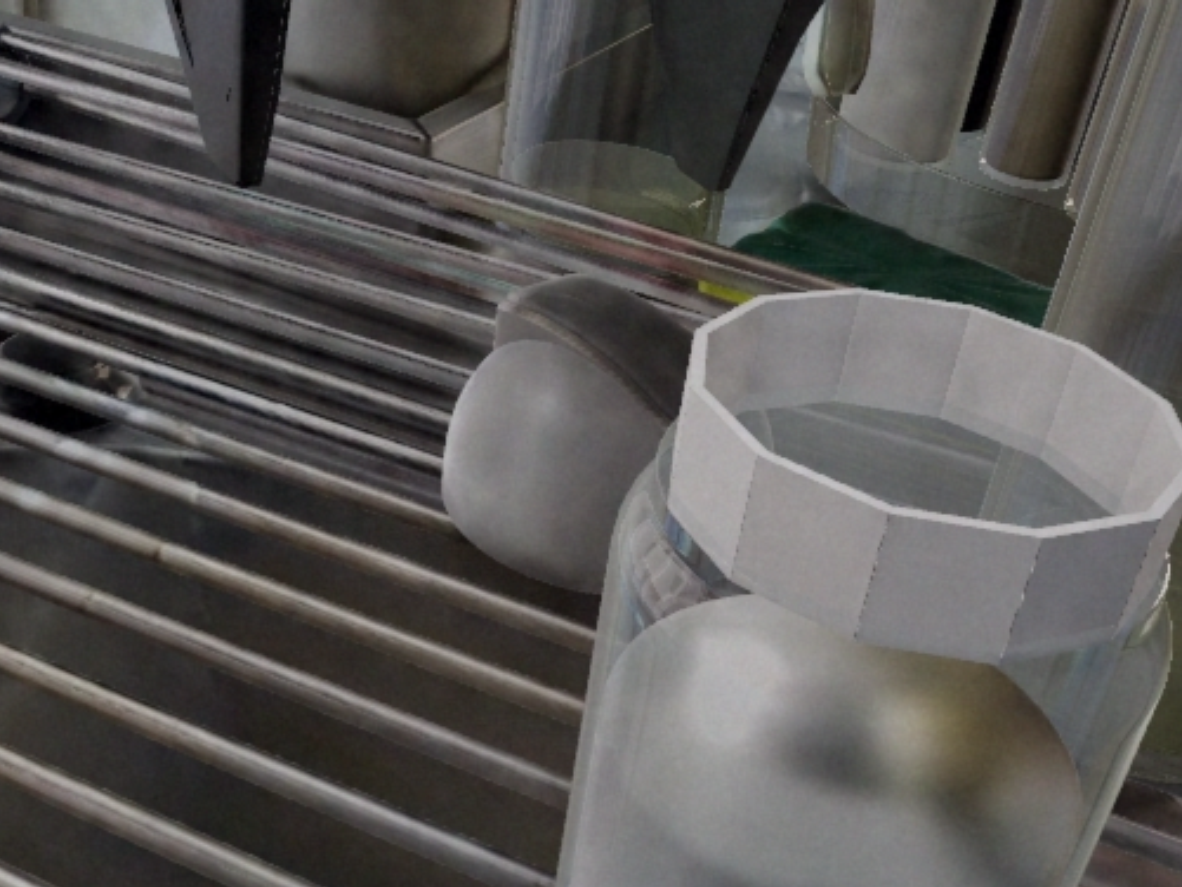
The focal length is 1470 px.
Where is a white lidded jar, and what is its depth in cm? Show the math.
Position in the image: (775, 706)
Endpoints: (597, 635), (1148, 724)
Apparent span = sqrt((1148 - 597)^2 + (724 - 635)^2) = 558 px
Actual span: about 5.9 cm
Distance = focal length * actual span / apparent span = 1470 * 5.9 / 558 = 15.5 cm
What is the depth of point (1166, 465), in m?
0.16
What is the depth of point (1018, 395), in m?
0.18
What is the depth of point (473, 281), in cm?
42.4
